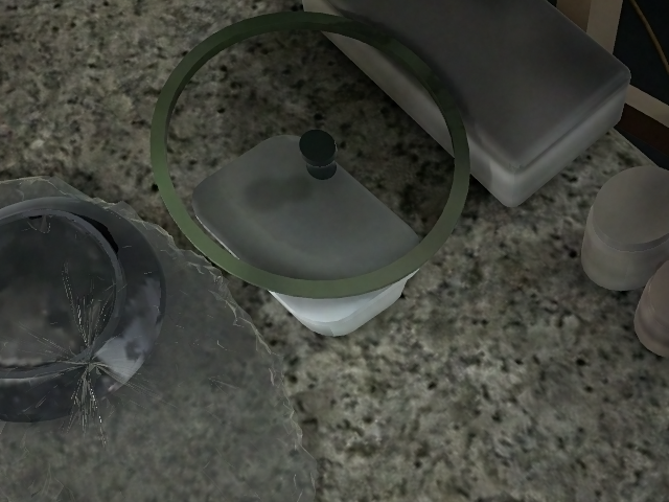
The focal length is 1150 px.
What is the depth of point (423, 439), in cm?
62.8
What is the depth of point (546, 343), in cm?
64.5
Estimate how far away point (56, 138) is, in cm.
73.7
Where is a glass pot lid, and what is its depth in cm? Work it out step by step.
Position in the image: (281, 157)
Opposite edges: (150, 155), (469, 155)
Span in the image = 469 - 150 = 319 px
True span ≈ 17.5 cm
Depth = focal length · true span / span in the image = 1150 · 17.5 / 319 = 63.1 cm
